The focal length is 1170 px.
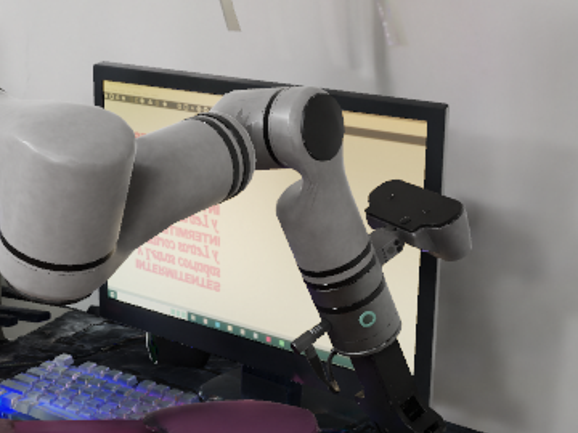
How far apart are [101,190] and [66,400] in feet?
2.146

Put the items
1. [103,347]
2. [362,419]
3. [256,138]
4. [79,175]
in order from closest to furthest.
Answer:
1. [79,175]
2. [256,138]
3. [362,419]
4. [103,347]

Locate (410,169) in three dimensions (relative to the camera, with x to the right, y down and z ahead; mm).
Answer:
(110, -43, 1063)

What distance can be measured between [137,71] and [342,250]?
0.492m

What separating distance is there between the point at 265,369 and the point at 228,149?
52.6 cm

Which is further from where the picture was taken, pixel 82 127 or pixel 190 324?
pixel 190 324

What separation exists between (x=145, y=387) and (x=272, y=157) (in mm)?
531

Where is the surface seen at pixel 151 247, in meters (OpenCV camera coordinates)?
(-0.152, 0.035, 1.284)

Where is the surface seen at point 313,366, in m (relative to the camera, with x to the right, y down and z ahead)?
(0.019, 0.112, 0.870)

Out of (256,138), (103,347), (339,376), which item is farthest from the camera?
(103,347)

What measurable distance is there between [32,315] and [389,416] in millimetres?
581

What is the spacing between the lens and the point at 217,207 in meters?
1.214

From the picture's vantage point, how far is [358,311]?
0.855m

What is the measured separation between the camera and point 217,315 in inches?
48.94

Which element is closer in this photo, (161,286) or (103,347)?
(161,286)

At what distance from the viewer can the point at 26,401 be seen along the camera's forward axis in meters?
1.217

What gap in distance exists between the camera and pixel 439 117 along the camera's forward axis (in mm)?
1033

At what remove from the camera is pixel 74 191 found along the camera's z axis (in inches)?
24.00

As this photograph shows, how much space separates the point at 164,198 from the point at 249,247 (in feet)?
1.672

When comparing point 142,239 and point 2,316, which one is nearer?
point 142,239

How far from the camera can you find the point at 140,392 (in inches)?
48.87

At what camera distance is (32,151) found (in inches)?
23.72

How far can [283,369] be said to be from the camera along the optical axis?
1.199 m
